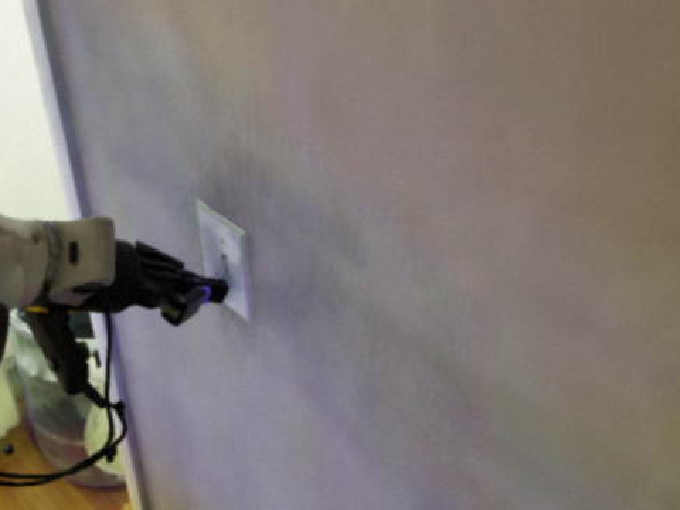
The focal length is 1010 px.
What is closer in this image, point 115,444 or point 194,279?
point 115,444

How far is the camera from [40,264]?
925 mm

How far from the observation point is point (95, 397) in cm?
95.7

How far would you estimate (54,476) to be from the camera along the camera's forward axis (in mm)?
1013

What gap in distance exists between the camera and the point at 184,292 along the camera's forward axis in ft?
3.568

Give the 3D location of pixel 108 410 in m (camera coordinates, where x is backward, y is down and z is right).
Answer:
(-0.954, 0.146, -0.219)

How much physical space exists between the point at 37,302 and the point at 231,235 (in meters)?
0.211

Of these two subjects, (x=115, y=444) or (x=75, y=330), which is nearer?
(x=115, y=444)

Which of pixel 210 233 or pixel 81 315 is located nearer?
pixel 210 233

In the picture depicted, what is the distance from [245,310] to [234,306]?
23 millimetres

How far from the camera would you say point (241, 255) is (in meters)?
1.053

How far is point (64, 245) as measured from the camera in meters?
0.939

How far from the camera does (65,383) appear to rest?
97.3cm

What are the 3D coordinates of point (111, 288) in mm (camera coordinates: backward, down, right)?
(-982, 32, -223)

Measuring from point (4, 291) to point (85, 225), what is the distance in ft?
0.302

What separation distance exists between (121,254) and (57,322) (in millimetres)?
92

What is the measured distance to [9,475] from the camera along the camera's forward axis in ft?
3.328
